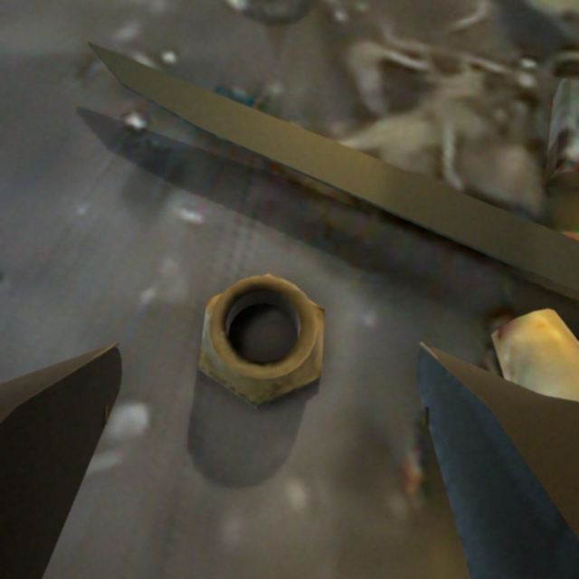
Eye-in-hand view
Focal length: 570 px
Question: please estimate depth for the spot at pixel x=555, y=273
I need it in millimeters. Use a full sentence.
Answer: Relative to the camera, the spot at pixel x=555, y=273 sits at a depth of 120 mm.

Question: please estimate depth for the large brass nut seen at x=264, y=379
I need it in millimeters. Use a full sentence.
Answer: Relative to the camera, the large brass nut seen at x=264, y=379 sits at a depth of 108 mm.

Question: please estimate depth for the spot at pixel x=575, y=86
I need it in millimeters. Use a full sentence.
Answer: Relative to the camera, the spot at pixel x=575, y=86 sits at a depth of 137 mm.

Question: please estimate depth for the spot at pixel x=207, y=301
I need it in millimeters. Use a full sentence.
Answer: Relative to the camera, the spot at pixel x=207, y=301 sits at a depth of 121 mm.

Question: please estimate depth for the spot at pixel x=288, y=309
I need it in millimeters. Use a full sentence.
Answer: Relative to the camera, the spot at pixel x=288, y=309 sits at a depth of 118 mm.

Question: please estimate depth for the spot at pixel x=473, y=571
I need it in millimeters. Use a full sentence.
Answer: Relative to the camera, the spot at pixel x=473, y=571 sits at a depth of 61 mm.

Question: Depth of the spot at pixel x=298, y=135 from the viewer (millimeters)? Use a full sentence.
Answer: Measured from the camera, the spot at pixel x=298, y=135 is 131 mm away.

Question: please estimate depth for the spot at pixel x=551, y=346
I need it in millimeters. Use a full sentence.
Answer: Relative to the camera, the spot at pixel x=551, y=346 sits at a depth of 111 mm.

